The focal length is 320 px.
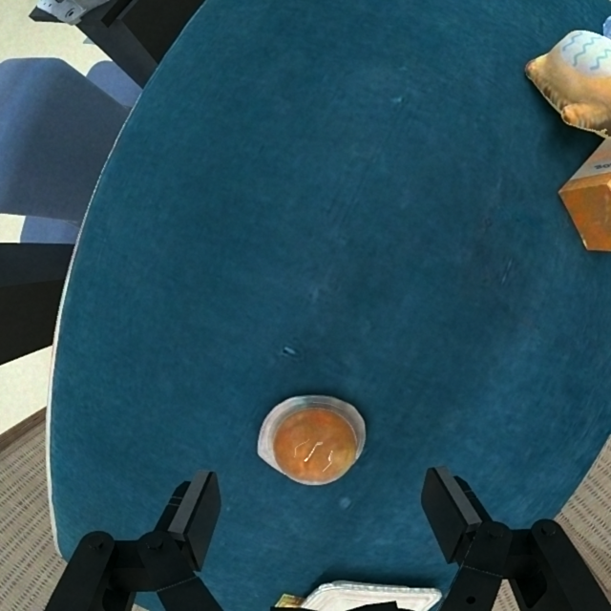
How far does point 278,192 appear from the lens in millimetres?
238

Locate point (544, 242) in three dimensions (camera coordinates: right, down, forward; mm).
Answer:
(232, -61, 240)

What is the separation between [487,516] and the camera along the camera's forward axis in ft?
0.258

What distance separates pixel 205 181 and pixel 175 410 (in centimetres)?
20.6

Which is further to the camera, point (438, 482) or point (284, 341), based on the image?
point (284, 341)

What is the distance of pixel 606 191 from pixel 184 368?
0.405 m

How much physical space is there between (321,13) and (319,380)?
347 mm

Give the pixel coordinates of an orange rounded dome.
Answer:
[290,435]

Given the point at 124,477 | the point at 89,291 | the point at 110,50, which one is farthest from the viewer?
the point at 110,50

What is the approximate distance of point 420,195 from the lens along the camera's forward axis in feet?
0.778

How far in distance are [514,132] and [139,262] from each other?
0.370 meters

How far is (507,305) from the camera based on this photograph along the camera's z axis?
0.817 feet

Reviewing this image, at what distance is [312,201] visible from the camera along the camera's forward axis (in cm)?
23.9

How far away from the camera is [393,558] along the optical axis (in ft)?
0.965

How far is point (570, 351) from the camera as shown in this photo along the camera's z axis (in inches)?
10.04

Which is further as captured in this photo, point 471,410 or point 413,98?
point 471,410

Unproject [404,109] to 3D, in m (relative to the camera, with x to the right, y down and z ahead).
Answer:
(0.085, -0.169, 0.226)

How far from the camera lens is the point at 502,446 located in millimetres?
270
